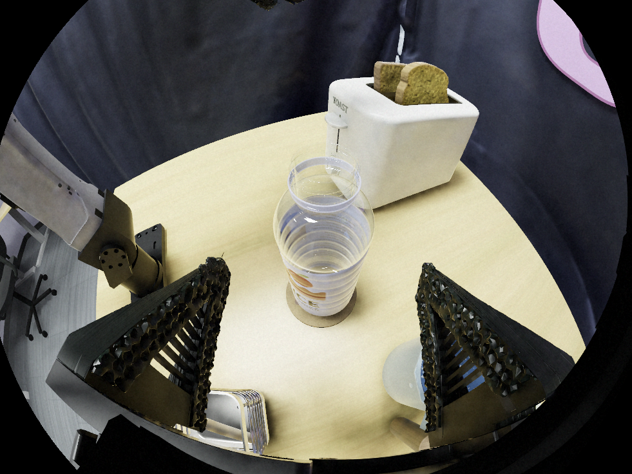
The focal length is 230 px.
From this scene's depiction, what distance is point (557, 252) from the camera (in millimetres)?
383

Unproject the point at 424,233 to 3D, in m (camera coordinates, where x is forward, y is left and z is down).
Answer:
(0.337, -0.171, -0.006)

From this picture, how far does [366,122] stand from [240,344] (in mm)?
304

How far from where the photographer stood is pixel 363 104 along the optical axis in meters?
0.236

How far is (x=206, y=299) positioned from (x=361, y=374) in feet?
0.731

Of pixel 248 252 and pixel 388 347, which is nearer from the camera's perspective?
pixel 388 347

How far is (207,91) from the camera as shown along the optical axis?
1.996ft

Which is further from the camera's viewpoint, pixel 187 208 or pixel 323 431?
pixel 187 208

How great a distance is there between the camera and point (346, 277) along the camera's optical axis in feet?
0.566

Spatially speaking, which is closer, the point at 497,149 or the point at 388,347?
the point at 388,347

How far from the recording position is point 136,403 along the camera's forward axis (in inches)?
1.53

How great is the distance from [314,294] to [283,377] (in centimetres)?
12.5

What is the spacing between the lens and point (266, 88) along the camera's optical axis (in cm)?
63.4

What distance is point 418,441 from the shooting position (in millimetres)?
119

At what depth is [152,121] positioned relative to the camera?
1.994 feet

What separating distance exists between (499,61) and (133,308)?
0.741 meters

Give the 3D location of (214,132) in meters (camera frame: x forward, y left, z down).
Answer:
(0.757, 0.387, -0.398)
